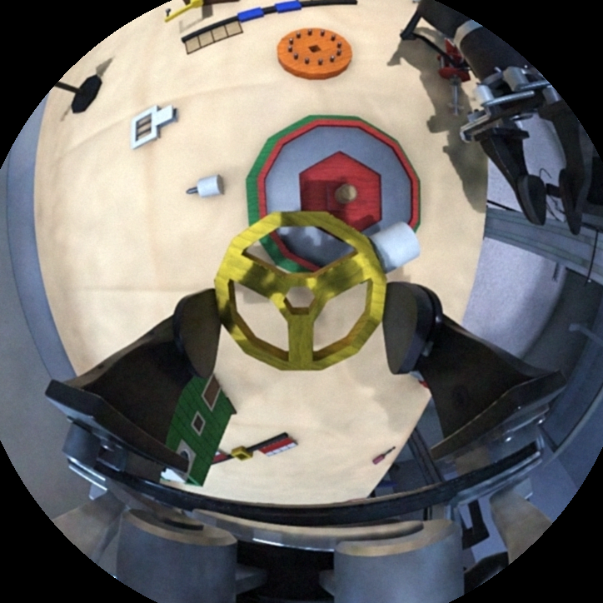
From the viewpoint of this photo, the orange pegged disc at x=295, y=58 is 13 cm away.
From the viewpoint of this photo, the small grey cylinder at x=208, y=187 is 18 cm away.
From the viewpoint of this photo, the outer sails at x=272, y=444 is 33 cm away.
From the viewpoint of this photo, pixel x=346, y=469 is 38 cm away.
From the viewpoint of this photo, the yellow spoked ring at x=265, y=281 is 11 cm away.
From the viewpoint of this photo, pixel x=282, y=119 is 17 cm away.
